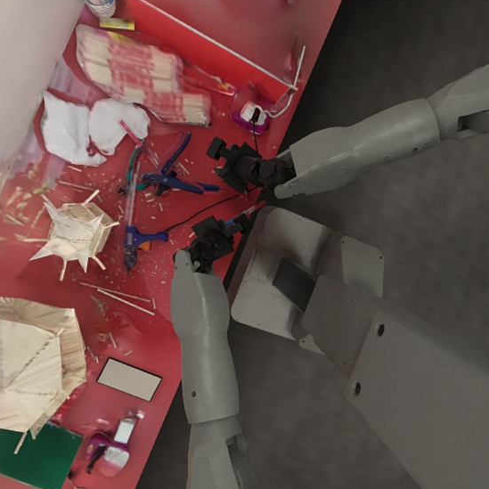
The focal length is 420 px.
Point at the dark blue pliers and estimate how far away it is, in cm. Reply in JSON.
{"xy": [166, 180], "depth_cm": 109.0}
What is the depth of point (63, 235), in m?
0.874
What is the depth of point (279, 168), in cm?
83.9
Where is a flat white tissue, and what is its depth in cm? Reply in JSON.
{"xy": [107, 125], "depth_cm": 105.5}
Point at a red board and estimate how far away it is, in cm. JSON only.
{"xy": [279, 88], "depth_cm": 106.4}
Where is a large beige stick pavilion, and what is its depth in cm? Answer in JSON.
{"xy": [52, 338], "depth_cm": 85.1}
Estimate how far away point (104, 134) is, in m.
1.057
